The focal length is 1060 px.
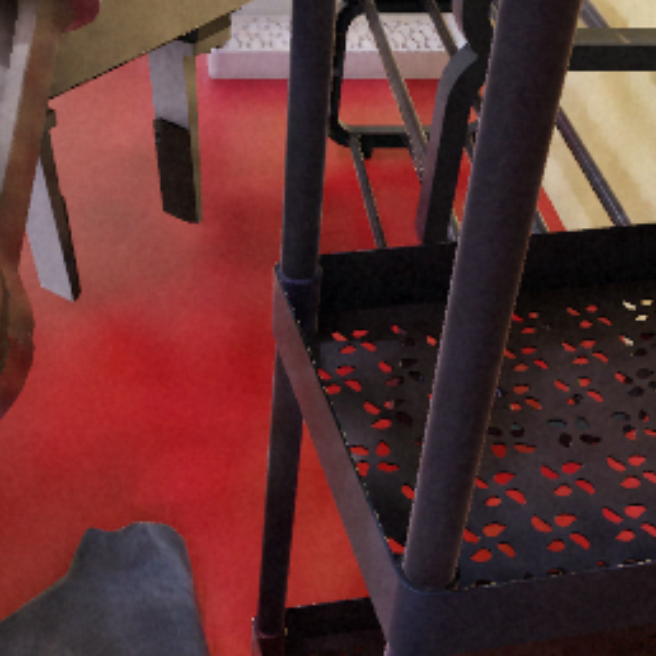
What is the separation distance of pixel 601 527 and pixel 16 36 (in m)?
0.290

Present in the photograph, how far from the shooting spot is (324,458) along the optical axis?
1.459 ft

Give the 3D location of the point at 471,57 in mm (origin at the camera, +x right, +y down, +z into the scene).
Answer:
(84, -160, 662)

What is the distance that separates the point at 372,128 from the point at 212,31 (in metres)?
0.760

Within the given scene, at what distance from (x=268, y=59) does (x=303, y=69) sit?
0.985m

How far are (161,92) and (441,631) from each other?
289mm

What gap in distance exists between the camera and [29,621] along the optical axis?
678 mm

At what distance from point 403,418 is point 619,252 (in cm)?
29.9

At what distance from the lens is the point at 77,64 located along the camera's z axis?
431mm

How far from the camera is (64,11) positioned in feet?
0.985

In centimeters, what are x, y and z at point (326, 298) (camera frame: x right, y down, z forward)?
(-0.1, -1.4, 53.0)

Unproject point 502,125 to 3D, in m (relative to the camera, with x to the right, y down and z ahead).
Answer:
(0.040, -0.046, 0.258)

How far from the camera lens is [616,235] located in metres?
0.556

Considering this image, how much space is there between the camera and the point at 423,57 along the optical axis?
1416 millimetres

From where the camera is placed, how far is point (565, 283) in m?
0.566

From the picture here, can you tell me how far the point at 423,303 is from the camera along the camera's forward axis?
548mm

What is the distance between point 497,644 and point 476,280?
0.531 ft

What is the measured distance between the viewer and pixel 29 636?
2.190 ft
